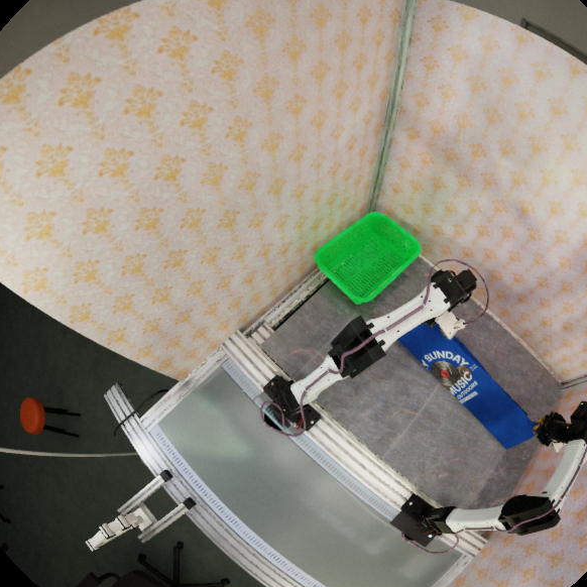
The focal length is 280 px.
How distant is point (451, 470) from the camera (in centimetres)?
67.3

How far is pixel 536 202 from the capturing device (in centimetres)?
53.0

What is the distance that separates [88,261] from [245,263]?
424 millimetres

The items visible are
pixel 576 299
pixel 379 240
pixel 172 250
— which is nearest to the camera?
pixel 172 250

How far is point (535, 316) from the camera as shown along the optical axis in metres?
0.751

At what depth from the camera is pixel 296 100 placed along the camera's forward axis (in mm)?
456

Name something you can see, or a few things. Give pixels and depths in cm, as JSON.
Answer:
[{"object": "green basket", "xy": [372, 231], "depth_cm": 110.6}]

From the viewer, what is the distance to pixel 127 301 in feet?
1.604

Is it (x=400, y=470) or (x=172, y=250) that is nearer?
(x=172, y=250)

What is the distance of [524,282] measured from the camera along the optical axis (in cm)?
72.1

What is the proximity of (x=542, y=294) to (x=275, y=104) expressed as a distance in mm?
998

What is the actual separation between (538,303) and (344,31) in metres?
1.026

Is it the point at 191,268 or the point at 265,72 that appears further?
the point at 191,268

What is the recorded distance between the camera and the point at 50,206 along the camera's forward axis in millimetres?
260

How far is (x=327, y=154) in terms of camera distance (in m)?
0.659

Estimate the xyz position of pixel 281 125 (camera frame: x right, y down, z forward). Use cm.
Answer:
(-2.6, -33.8, 48.4)

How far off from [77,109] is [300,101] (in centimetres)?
41.3

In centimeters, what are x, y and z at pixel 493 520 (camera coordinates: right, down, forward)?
(44.9, 52.7, 35.2)
